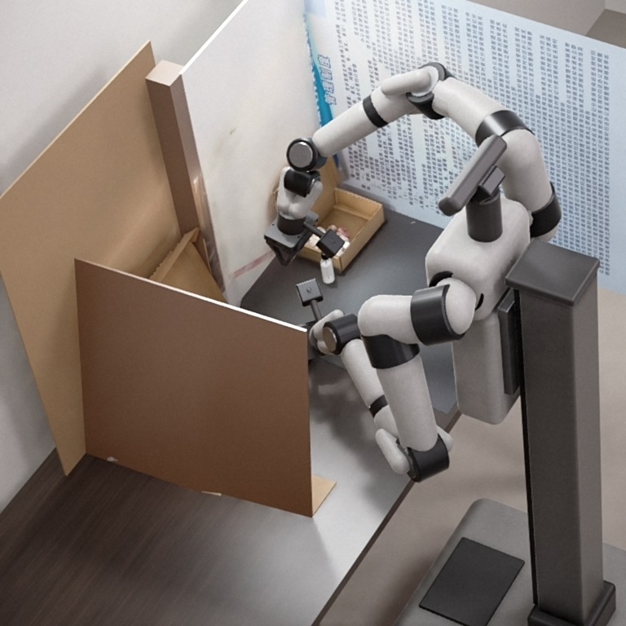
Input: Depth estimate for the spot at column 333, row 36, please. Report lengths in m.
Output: 3.97 meters
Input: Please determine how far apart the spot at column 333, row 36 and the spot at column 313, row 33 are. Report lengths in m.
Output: 0.05 meters
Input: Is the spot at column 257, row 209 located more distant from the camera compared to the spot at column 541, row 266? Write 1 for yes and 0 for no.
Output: 1
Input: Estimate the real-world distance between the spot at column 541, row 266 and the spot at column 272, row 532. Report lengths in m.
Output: 0.72 meters
